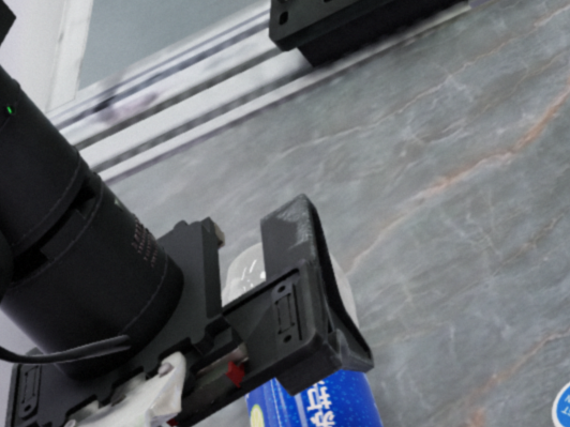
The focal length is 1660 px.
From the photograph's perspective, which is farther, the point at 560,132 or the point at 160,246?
the point at 560,132

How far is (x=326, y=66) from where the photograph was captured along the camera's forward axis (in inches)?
37.02

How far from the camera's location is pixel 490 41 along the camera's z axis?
0.865m

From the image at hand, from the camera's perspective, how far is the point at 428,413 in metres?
0.729

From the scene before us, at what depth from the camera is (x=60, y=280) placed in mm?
554

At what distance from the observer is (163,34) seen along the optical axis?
1.060 metres

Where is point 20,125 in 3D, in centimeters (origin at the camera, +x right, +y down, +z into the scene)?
(-8.6, -2.9, 54.1)

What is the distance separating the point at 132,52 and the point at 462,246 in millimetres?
360

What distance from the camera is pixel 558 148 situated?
2.577 feet

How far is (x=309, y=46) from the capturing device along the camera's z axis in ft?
3.073

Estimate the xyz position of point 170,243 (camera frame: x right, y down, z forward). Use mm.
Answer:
(-42, 11, 617)

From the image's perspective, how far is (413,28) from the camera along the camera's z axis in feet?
3.004

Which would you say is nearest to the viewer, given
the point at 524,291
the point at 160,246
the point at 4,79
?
the point at 4,79

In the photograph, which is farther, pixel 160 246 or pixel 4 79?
pixel 160 246

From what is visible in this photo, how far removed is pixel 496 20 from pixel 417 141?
0.266 ft

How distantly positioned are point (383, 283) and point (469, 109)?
106 mm

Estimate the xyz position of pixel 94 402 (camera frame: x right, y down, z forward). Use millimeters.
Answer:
(-65, 65, 569)

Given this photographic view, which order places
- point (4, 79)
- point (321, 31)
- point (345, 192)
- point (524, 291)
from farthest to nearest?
point (321, 31) > point (345, 192) > point (524, 291) > point (4, 79)

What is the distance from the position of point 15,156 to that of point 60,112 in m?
0.542

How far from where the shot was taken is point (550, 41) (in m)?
0.837

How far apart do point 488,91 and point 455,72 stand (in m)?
0.030

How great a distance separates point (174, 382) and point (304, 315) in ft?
0.170
